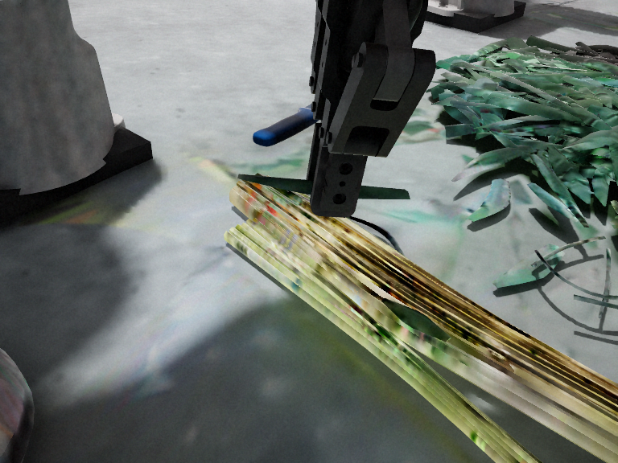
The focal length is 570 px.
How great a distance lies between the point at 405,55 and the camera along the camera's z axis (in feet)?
0.62

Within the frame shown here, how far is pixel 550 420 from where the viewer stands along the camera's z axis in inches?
11.48

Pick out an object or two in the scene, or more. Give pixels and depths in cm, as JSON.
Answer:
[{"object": "blue handled knife", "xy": [289, 129], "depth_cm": 56.3}]

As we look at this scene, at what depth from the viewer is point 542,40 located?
0.80 m

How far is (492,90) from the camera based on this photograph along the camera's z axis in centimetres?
60.9

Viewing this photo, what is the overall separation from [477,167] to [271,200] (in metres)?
0.19

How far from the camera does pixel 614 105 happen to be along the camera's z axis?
23.31 inches

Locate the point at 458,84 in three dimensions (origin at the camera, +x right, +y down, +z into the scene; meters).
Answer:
(0.171, -0.168, 0.656)

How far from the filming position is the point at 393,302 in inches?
13.30

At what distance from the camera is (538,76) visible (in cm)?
65.0

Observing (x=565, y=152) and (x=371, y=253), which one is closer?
(x=371, y=253)

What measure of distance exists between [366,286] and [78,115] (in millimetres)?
273

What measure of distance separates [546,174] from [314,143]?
0.947ft

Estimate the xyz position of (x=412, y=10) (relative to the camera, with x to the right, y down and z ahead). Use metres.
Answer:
(0.036, -0.077, 0.201)

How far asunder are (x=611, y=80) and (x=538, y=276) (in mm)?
384

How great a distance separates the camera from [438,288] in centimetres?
35.9

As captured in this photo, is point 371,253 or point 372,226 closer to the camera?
point 371,253

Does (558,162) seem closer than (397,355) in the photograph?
No
